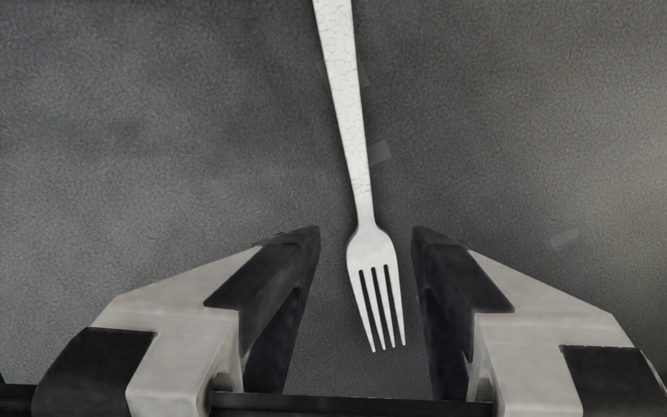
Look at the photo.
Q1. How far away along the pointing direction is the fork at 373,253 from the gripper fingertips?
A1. 8.2 centimetres

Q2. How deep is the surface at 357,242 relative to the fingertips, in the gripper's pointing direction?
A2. 8.0 centimetres

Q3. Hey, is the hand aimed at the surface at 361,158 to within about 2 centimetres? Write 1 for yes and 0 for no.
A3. 1

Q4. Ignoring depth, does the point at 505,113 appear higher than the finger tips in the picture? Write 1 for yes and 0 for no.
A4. 1

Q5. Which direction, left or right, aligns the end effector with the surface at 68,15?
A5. left

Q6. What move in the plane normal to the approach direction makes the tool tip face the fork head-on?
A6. right 0.6 centimetres, down 6.5 centimetres

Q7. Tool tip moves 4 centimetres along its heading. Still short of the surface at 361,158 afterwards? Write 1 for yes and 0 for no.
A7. 1

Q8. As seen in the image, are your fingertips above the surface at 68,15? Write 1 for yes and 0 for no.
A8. 0

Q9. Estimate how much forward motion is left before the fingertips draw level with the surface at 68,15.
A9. 6.8 centimetres

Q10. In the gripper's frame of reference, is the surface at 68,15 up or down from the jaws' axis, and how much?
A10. up 5.5 centimetres

